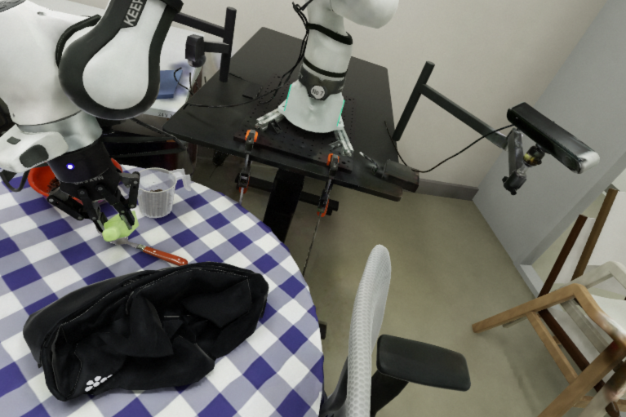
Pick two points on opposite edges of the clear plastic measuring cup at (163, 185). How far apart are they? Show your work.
Physical size ~ 10.8 cm
Endpoints: (162, 216), (165, 168)
Apparent size = sqrt((165 - 162)**2 + (216 - 168)**2) = 48 px
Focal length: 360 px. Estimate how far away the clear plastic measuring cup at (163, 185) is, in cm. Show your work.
Depth = focal length * physical size / apparent size = 360 * 10.8 / 48 = 81.0 cm
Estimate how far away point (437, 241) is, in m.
2.261
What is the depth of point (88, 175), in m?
0.527
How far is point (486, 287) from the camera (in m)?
2.077
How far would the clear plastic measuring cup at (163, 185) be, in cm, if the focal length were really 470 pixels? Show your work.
Depth = focal length * physical size / apparent size = 470 * 10.8 / 48 = 105.8 cm
